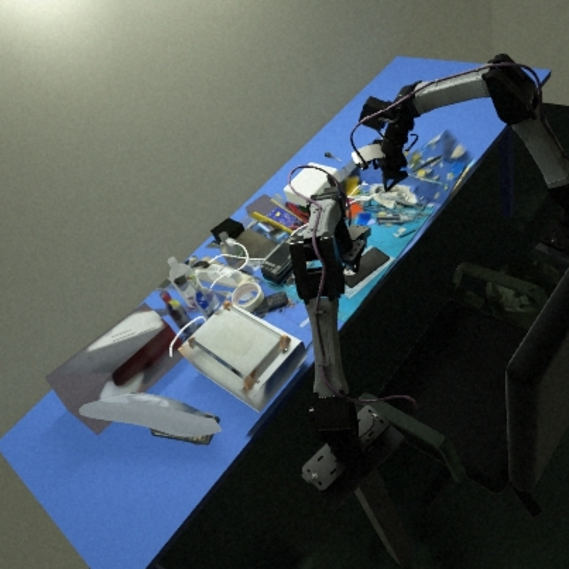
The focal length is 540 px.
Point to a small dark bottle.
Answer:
(174, 307)

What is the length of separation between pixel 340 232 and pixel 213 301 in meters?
0.411

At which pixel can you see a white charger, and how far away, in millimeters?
(213,271), 1577 millimeters

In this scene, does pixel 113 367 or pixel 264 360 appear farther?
pixel 113 367

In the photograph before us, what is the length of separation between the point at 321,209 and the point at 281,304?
1.262 ft

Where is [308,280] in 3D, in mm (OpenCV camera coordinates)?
(48, -9, 1085)

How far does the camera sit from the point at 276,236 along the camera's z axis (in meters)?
1.643

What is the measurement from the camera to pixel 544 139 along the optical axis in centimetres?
117.3

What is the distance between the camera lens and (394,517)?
137.8cm

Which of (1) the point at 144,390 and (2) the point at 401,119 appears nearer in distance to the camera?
(2) the point at 401,119

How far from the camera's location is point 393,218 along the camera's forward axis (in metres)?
1.579

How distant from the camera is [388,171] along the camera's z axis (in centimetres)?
140.3

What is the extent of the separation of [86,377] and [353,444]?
0.697 meters

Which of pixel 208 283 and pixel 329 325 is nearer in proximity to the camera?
pixel 329 325

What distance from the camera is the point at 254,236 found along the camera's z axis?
1.696 metres

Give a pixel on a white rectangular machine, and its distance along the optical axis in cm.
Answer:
(257, 345), 128.7 cm

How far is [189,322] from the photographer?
1451mm

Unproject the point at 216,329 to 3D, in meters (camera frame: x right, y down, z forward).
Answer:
(-0.170, 0.113, 1.361)

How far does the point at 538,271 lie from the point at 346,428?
46.99 inches

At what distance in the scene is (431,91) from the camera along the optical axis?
1214 millimetres
